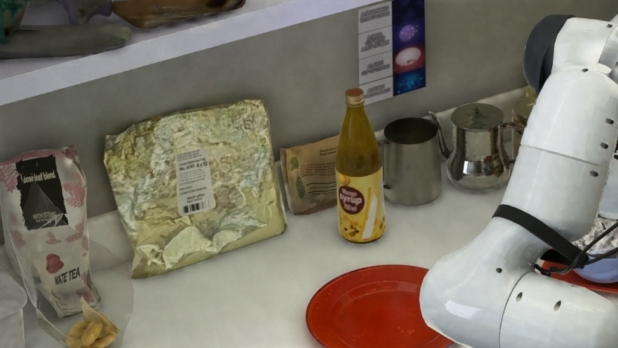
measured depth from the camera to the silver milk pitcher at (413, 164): 3.1 metres
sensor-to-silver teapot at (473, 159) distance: 3.2 metres
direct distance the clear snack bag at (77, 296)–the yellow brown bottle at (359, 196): 0.5 metres
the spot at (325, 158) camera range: 3.1 metres
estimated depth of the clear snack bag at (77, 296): 2.8 metres
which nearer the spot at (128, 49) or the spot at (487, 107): the spot at (128, 49)
